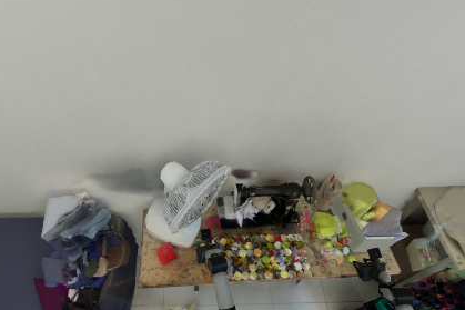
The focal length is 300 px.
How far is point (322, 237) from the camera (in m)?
1.469
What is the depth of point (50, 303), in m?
1.381
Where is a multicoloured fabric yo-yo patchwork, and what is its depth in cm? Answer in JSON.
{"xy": [261, 275], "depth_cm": 136.2}
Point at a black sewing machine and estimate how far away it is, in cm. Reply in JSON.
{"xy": [279, 193], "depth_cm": 136.6}
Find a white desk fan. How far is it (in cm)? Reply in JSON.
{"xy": [162, 225], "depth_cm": 145.9}
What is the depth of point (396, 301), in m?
1.078
